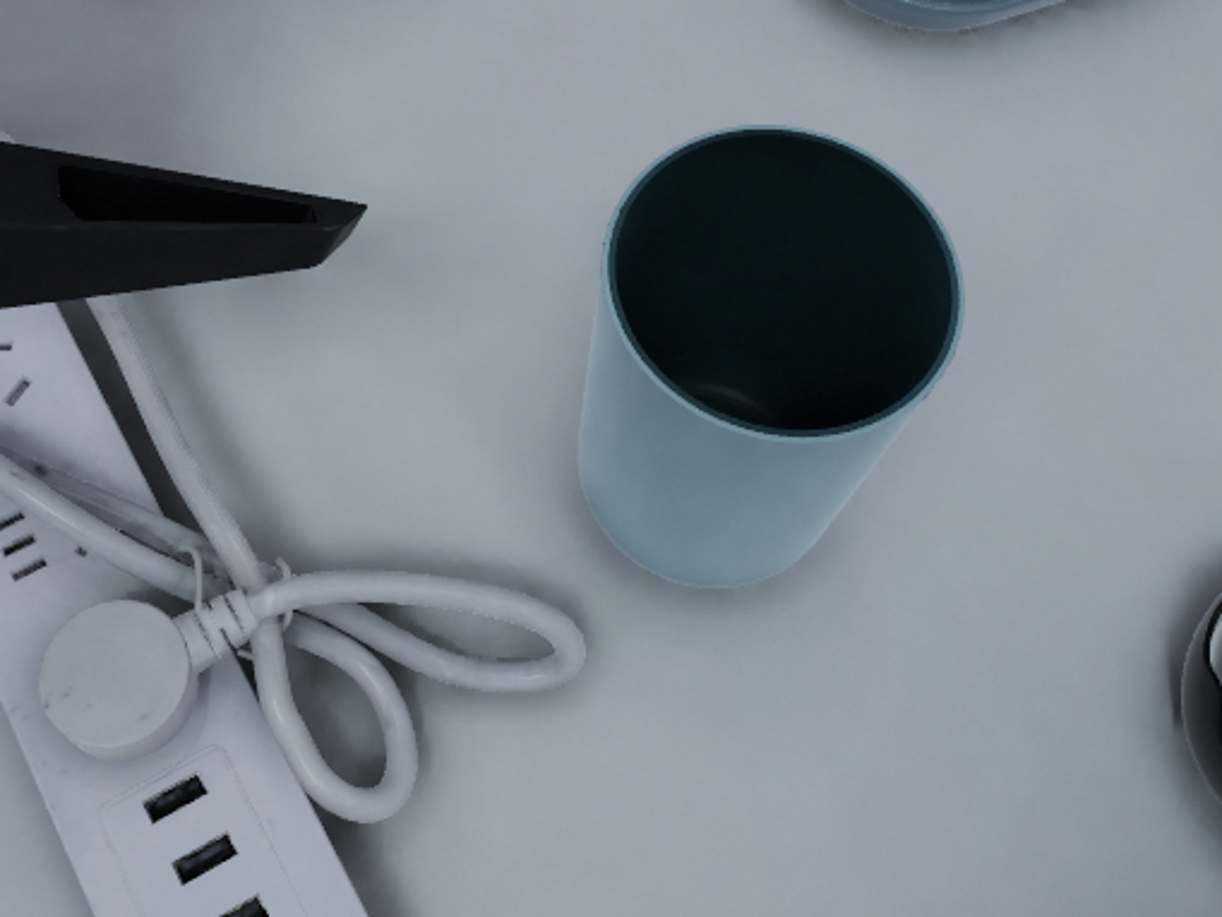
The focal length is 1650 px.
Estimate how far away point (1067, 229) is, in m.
0.46
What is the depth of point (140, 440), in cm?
41.6
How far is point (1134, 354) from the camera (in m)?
0.44
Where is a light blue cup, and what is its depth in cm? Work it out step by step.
Position in the image: (702, 462)
Opposite edges: (603, 242), (882, 455)
Size in pixels = √((882 - 603)² + (455 - 242)²) = 351 px
Actual size ≈ 6.9 cm
Depth = focal length · actual size / size in pixels = 1650 · 6.9 / 351 = 32.4 cm
